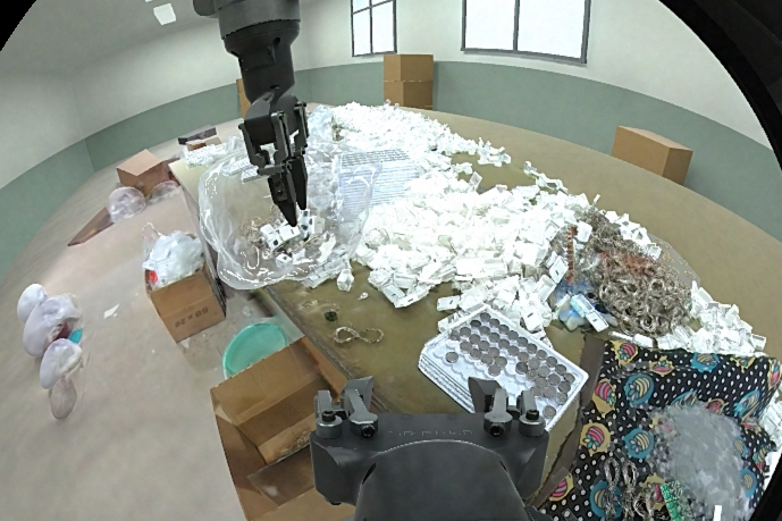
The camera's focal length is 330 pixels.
Before grasping, in my camera's picture, do I need to go up or down to point straight at pixel <380, 259>? Use a full sentence.
In the wrist camera image, pointing straight at pixel <380, 259> requires the gripper to move up.
Along the gripper's pointing direction, would pixel <380, 259> lie beyond a 450 mm advance? (yes/no)
No
how far should the hand go to the side and up or down to be in front of pixel <642, 425>
Use millimeters. Use a full sentence.
The planar move that aligns the end effector with pixel <642, 425> is 212 mm right and 62 mm down.
